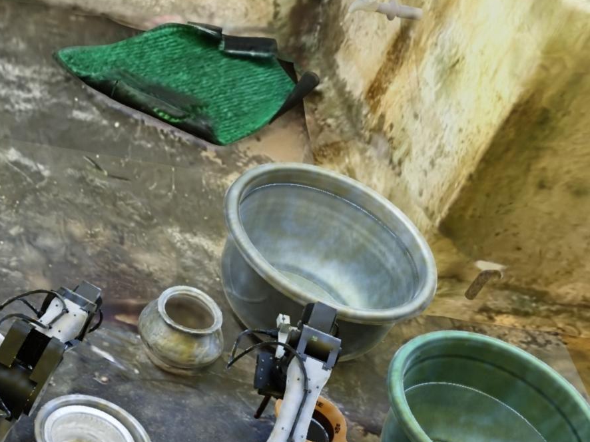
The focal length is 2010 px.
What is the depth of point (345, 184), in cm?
420.9
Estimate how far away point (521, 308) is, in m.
4.49
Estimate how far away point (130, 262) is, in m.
4.10
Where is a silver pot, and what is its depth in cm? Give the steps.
Location: (176, 314)
Edges: (137, 329), (221, 324)
Size in pixels = √((221 - 137)² + (329 - 324)²) = 84 px
True size ≈ 16.1 cm
Depth = focal length × true size / size in pixels = 2010 × 16.1 / 84 = 385.3 cm
